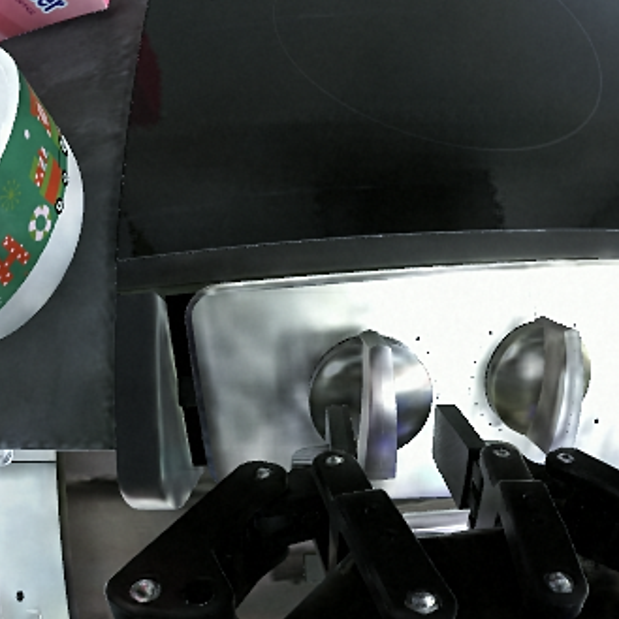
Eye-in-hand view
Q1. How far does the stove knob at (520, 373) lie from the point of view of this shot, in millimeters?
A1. 182

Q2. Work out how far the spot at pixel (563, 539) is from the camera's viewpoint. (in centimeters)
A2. 7.5

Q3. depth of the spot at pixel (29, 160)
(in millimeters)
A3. 134

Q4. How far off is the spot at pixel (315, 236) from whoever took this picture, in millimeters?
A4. 199

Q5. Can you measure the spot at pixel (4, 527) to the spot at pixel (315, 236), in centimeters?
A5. 82.4

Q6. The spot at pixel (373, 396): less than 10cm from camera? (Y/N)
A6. N

